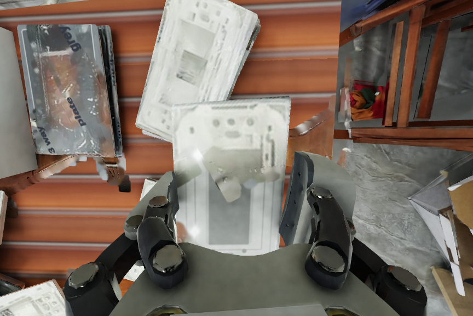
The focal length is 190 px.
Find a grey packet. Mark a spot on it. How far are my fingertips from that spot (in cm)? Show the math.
Where the fingertips would meet: at (229, 178), depth: about 13.6 cm
Grey packet: at (107, 30), depth: about 18.8 cm
Forward = object depth - fingertip depth = 18.8 - 13.6 = 5.2 cm
Right of the fingertips: about -11.9 cm
Down from the fingertips: about -14.0 cm
Straight-line distance = sqrt(forward^2 + right^2 + down^2) = sqrt(5.2^2 + (-11.9)^2 + (-14.0)^2) = 19.1 cm
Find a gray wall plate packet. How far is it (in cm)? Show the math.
Location: (73, 60)
Edges: (57, 24), (75, 155)
Span in pixels = sqrt((75 - 57)^2 + (155 - 24)^2) = 132 px
Actual span: about 12.4 cm
Depth = focal length * actual span / span in pixels = 190 * 12.4 / 132 = 17.8 cm
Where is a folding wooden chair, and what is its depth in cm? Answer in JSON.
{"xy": [460, 134], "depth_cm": 37.6}
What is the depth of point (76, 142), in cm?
19.2
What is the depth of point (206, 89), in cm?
16.7
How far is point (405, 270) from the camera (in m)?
0.06
